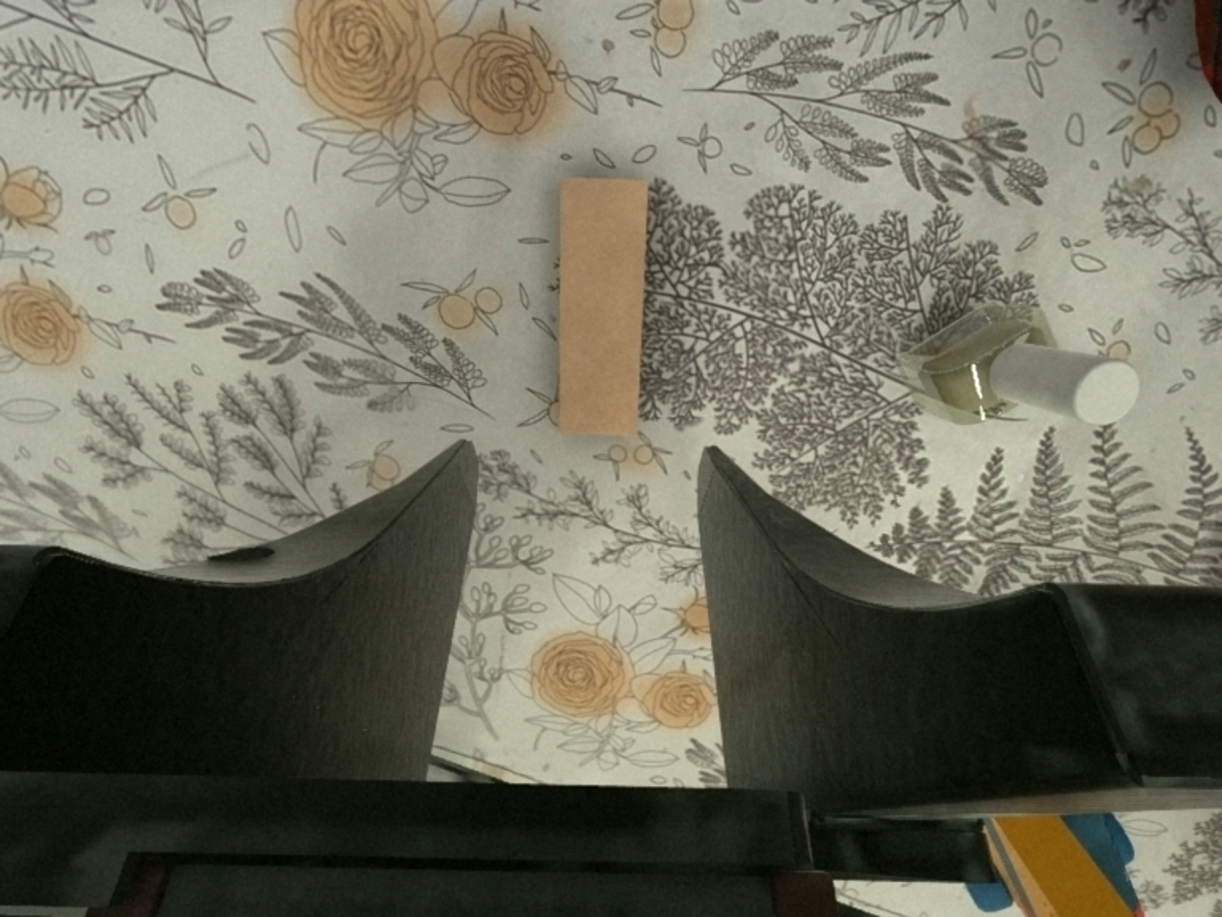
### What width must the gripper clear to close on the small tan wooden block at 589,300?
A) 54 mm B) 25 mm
B) 25 mm

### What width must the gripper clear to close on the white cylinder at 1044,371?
16 mm

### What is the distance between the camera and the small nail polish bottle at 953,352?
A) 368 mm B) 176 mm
B) 176 mm

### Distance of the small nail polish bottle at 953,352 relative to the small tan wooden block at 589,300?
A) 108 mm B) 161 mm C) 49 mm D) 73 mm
A) 108 mm

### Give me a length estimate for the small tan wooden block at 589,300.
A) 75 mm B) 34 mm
A) 75 mm

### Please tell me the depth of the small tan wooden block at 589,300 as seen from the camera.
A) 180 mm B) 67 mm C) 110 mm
A) 180 mm

